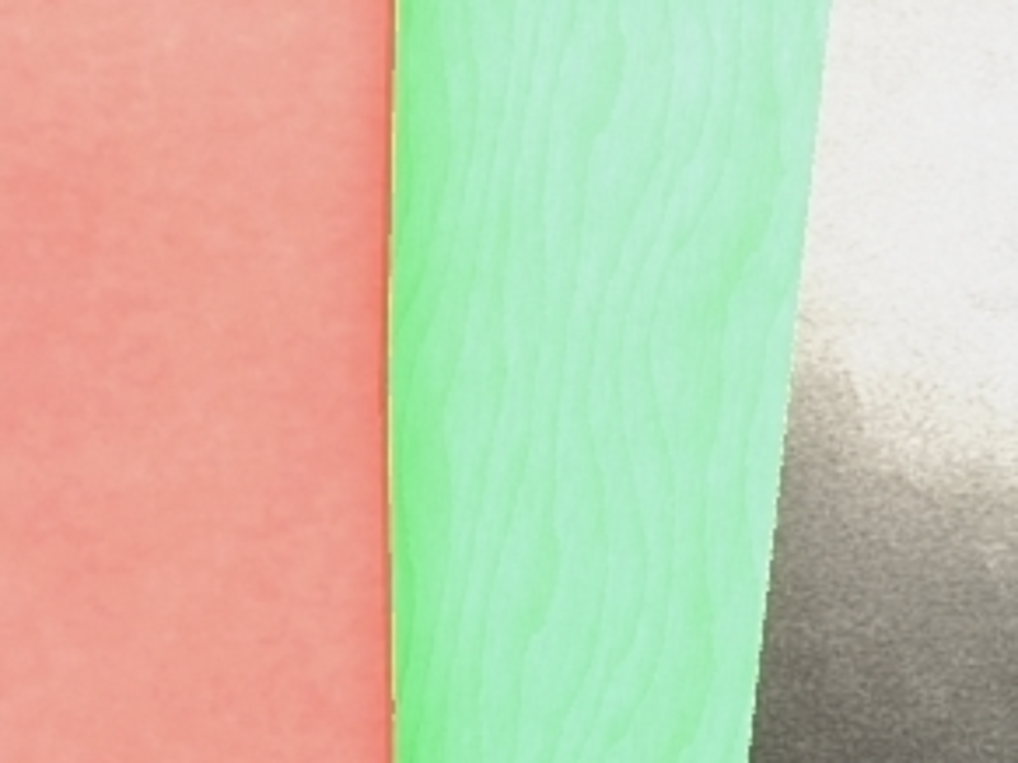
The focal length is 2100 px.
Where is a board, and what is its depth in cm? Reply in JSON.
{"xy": [529, 680], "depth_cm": 27.2}
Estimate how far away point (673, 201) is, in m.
0.27
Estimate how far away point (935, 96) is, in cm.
34.1
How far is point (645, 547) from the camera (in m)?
0.27
